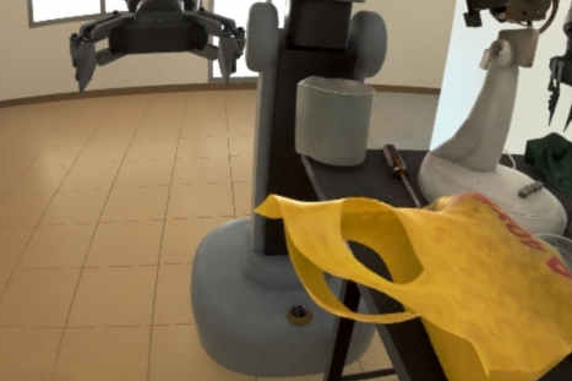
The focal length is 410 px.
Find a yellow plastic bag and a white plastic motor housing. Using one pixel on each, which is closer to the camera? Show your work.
Yellow plastic bag: pixel (502, 306), depth ≈ 22.5 cm
White plastic motor housing: pixel (319, 114), depth ≈ 57.7 cm
Depths: 22.5 < 57.7
Closer to the camera: yellow plastic bag
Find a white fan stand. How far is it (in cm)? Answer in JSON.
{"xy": [529, 207], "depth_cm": 49.7}
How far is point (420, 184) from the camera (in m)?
0.586
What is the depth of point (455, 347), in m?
0.254
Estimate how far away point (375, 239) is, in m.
0.256
